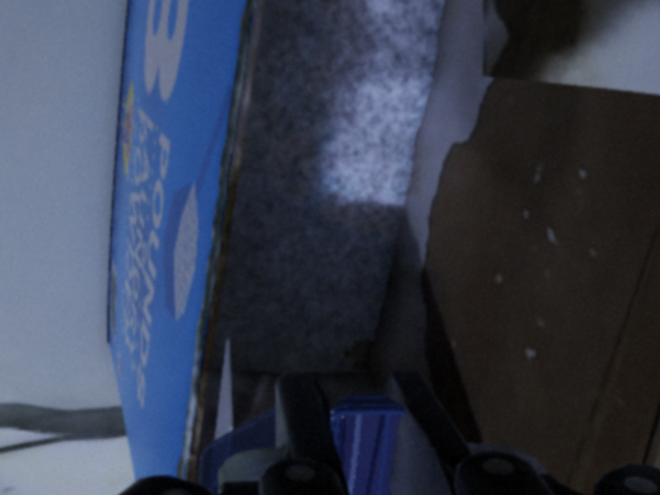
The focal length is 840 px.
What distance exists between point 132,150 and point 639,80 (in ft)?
0.797

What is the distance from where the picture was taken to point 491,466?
12.6cm

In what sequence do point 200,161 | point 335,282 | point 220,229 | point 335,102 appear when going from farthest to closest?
point 335,282
point 335,102
point 200,161
point 220,229

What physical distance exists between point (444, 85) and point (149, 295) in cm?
20.3

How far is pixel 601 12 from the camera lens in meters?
0.238

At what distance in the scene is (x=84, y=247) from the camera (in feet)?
1.588

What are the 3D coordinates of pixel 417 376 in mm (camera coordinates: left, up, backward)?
(-17, -25, -164)

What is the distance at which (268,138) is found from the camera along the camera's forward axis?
17.76 inches

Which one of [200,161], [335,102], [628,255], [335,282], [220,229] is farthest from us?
[335,282]

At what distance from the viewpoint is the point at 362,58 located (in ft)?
1.495

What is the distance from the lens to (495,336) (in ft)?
1.287

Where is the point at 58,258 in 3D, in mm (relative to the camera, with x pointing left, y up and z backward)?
(160, -6, -480)

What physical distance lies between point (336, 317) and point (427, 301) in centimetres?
6.6

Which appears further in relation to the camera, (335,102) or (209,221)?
(335,102)

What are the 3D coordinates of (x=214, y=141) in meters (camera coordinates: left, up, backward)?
(0.037, 0.034, -0.267)

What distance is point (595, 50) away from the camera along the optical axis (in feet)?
0.791

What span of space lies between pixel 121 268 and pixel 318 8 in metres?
0.170

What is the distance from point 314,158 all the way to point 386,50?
0.226 feet

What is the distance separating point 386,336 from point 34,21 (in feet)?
0.876

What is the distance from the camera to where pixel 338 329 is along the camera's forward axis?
50.5cm

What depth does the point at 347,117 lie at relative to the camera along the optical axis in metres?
0.463

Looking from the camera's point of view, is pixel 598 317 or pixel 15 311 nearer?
pixel 598 317

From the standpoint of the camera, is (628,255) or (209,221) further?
(628,255)
